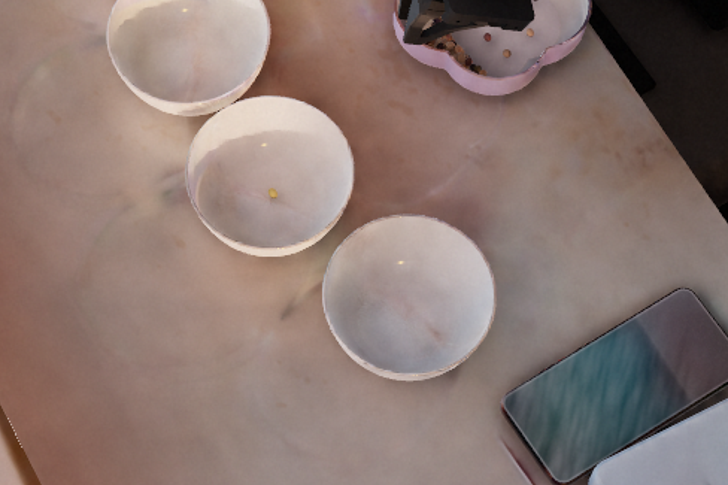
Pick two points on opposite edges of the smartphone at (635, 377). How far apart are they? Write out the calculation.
Physical size ≈ 16.6 cm
Edges: (525, 447), (719, 325)
Size in pixels = √((719 − 525)² + (447 − 325)²) = 229 px
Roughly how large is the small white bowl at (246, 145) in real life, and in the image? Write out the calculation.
Physical size ≈ 12.1 cm
Edges: (212, 232), (328, 116)
Size in pixels = √((328 − 212)² + (232 − 116)²) = 164 px
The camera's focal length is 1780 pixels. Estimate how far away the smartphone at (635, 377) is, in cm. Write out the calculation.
Distance from the camera = focal length × physical size / size in pixels = 1780 × 16.6 / 229 = 129.0 cm
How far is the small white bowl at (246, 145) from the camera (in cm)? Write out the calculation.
Distance from the camera = focal length × physical size / size in pixels = 1780 × 12.1 / 164 = 131.3 cm
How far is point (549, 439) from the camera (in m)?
1.218
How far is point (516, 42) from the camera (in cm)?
134.4
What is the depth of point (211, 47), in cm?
134.0
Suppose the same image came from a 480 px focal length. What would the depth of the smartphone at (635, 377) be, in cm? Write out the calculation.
Distance from the camera = focal length × physical size / size in pixels = 480 × 16.6 / 229 = 34.8 cm
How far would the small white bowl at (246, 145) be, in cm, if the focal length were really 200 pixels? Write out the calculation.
Distance from the camera = focal length × physical size / size in pixels = 200 × 12.1 / 164 = 14.8 cm
